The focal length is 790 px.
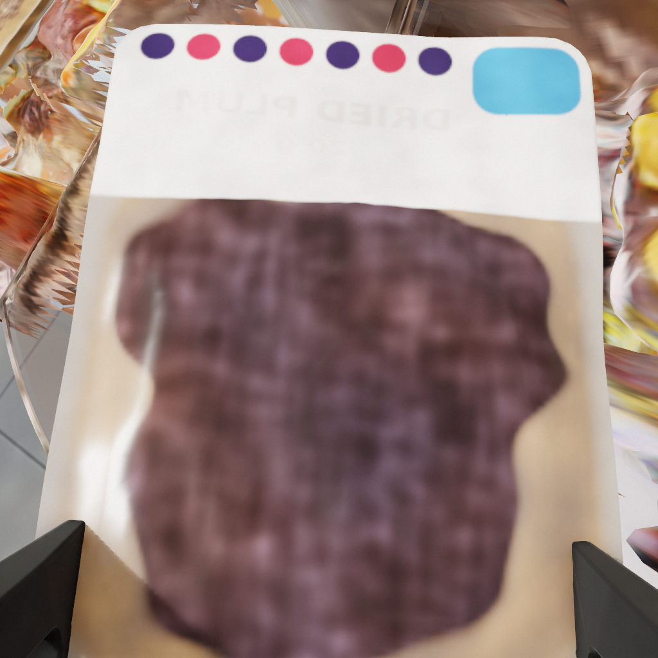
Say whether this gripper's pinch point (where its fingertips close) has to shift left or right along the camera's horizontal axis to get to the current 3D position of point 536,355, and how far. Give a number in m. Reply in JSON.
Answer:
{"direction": "right", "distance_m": 0.030}

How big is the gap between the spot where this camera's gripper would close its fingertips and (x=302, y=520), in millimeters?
11

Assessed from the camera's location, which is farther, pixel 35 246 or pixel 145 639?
pixel 35 246

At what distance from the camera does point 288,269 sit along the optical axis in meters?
0.116

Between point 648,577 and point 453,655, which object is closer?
point 453,655

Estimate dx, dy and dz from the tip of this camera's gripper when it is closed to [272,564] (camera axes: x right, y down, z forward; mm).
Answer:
(-7, -3, -9)

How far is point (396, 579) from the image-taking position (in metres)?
0.103

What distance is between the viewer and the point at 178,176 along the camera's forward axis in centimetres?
12.4

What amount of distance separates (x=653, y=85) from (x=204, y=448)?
0.690ft

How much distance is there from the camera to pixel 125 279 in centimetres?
11.8

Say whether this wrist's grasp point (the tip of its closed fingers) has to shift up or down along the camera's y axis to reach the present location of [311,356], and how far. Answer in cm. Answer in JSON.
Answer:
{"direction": "up", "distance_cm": 3.0}

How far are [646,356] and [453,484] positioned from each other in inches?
4.90

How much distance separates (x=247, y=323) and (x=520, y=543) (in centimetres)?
4.8

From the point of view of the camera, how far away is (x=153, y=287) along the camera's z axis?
0.116 m

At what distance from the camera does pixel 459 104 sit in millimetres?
131

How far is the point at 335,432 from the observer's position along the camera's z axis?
0.357 feet

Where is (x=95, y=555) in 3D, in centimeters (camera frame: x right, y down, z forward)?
(-3.1, 3.0, 10.5)

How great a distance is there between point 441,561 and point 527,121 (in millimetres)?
72

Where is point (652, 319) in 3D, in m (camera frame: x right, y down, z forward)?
(0.089, -0.003, 0.217)

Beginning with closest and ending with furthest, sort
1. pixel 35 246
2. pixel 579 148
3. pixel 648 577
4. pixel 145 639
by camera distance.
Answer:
pixel 145 639, pixel 579 148, pixel 648 577, pixel 35 246

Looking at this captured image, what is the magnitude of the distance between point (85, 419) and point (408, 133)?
0.068 metres

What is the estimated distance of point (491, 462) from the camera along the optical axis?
108 mm

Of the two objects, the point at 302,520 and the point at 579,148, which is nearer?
the point at 302,520

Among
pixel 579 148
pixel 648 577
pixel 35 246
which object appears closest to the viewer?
pixel 579 148

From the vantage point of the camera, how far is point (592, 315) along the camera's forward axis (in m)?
0.120

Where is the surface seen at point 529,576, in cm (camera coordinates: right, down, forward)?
(2.7, 3.3, 10.4)
